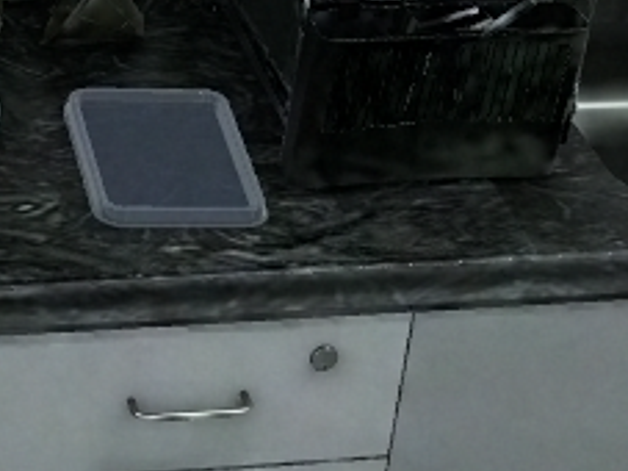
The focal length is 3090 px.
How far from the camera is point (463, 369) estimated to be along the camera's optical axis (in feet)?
9.018

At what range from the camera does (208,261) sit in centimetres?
261.8

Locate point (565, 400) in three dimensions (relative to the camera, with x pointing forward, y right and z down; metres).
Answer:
(2.804, 0.227, 0.149)

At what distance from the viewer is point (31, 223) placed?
2634 millimetres

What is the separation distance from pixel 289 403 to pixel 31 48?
17.62 inches

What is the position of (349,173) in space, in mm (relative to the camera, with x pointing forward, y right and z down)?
(2735, 32, -55)

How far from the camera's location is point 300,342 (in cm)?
267.8

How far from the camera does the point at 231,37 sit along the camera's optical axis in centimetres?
297.2

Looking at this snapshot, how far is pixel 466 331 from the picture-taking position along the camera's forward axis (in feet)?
8.943

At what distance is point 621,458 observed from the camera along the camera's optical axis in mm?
2862

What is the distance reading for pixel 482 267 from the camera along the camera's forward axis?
268.3cm
